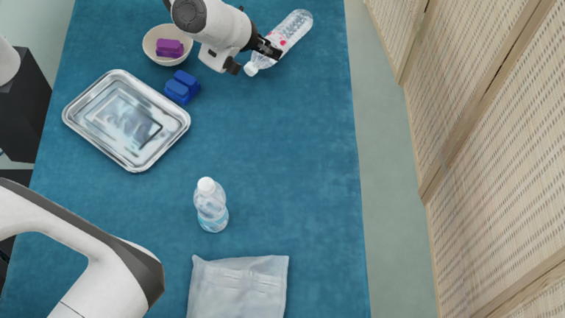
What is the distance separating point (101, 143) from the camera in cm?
121.1

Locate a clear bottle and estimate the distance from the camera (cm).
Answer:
(283, 39), 131.0 cm

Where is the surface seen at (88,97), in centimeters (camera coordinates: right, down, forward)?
(-45.0, -14.3, 127.2)

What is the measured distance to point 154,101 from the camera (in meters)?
1.276

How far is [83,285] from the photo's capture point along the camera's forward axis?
676 mm

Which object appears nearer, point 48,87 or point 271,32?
point 271,32

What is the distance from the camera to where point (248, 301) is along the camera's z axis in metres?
1.020

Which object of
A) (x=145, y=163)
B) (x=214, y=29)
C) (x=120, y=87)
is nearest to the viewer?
(x=214, y=29)

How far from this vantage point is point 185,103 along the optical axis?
1271 mm

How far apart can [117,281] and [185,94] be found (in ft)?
2.141

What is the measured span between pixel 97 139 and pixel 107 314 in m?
0.640

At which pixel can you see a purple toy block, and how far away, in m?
(178,50), 1.306 m

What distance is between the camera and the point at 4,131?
1.449 m

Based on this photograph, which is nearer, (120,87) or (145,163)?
(145,163)

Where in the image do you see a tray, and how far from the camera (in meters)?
(123, 105), 1.272 meters

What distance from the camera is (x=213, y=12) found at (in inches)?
38.57

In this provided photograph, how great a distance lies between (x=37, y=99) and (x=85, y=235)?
0.902 m

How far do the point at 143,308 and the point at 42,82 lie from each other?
3.156 ft

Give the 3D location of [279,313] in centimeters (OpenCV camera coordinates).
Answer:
(-0.6, 29.0, 102.7)

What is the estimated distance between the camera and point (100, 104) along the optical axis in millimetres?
1271
